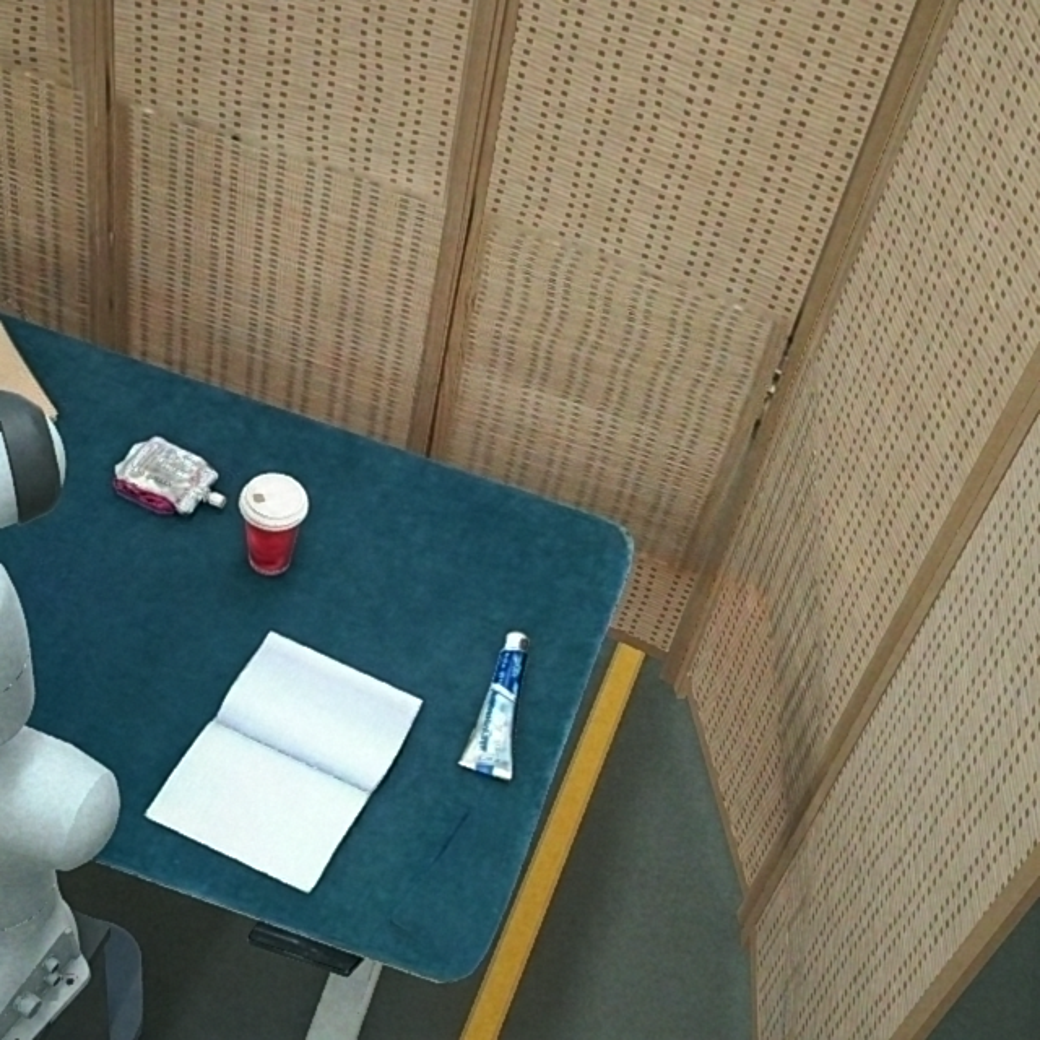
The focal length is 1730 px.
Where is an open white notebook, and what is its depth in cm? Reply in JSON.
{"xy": [332, 719], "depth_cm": 202.5}
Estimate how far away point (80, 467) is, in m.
2.23
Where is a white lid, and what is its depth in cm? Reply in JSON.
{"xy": [275, 491], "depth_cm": 210.3}
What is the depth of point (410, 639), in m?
2.14
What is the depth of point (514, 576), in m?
2.23
